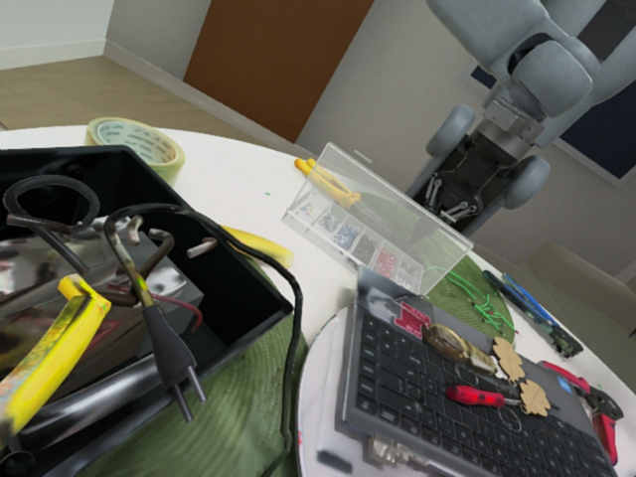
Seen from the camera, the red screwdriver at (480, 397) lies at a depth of 37.2 centimeters.
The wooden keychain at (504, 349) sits 47.7 centimeters from the camera.
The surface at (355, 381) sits 32.5 centimeters from the camera.
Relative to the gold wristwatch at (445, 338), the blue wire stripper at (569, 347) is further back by 26.2 centimeters.
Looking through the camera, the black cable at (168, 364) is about 18.5 centimeters away.
